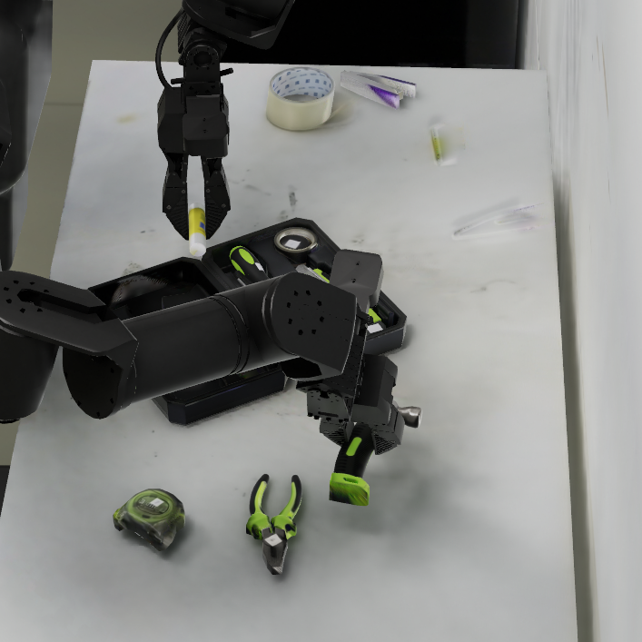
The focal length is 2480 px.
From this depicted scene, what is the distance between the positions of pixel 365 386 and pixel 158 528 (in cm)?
29.3

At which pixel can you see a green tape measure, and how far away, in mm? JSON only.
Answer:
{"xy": [145, 514], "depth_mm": 2591}

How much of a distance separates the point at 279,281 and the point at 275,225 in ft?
2.42

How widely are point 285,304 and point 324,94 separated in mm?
1045

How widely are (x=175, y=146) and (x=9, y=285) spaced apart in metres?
0.67

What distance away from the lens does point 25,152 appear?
2.56m

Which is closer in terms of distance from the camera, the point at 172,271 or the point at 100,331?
the point at 100,331

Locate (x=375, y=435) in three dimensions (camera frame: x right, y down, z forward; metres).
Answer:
(0.056, 0.118, 2.558)

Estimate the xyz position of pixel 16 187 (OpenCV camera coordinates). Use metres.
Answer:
(-0.327, -0.143, 2.668)

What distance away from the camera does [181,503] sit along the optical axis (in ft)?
8.55

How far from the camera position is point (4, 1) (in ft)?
8.17

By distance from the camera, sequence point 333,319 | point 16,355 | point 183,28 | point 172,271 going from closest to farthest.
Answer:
point 16,355 < point 333,319 < point 183,28 < point 172,271

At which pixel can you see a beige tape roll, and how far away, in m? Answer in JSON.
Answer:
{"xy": [287, 83], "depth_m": 3.267}

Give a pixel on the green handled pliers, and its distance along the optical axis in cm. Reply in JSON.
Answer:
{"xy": [275, 564], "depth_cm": 254.9}

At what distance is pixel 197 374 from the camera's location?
2.25m

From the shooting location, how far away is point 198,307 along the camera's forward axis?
2.26 meters

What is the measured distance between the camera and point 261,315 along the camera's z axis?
2.26m

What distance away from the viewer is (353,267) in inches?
96.70

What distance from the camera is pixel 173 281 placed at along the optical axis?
294.8cm

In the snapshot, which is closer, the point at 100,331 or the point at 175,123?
the point at 100,331
